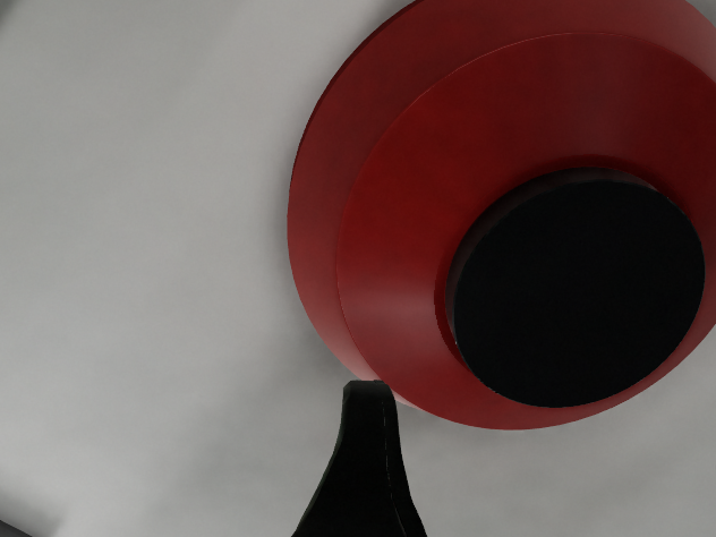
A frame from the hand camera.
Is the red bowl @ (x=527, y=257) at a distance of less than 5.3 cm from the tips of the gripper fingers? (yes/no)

yes

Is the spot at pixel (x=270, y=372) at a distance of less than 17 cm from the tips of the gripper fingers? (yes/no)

yes

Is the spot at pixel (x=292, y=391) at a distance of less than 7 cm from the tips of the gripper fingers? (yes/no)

no

